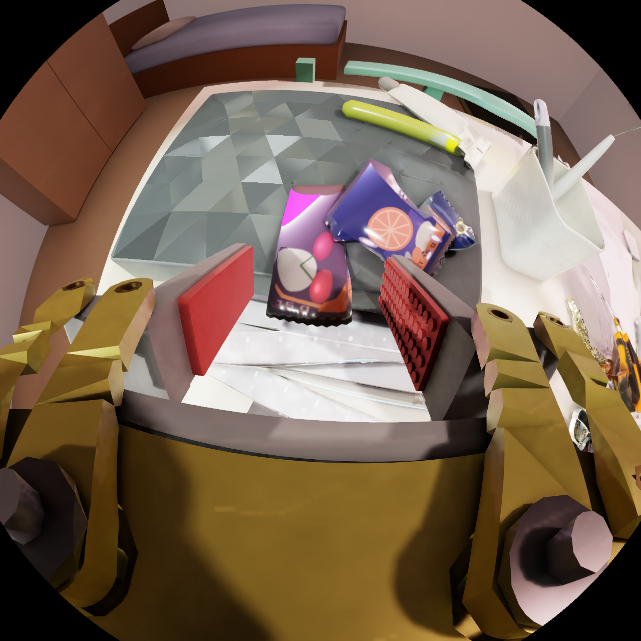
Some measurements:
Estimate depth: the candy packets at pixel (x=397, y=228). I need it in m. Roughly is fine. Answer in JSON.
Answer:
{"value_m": 0.13}
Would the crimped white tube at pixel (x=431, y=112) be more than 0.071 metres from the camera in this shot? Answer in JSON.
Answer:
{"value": true}
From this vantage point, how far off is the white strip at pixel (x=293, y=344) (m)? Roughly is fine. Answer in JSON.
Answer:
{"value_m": 0.17}
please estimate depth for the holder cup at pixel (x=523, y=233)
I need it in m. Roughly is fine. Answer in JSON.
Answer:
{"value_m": 0.16}
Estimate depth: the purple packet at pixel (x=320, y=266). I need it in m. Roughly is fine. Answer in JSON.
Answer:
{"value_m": 0.13}
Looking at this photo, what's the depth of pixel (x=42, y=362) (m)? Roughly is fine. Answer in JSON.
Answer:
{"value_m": 0.02}
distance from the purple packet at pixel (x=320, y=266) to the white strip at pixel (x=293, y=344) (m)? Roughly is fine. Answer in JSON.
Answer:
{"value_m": 0.06}
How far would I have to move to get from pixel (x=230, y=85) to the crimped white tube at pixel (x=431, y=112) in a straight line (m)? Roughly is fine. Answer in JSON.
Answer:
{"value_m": 0.27}
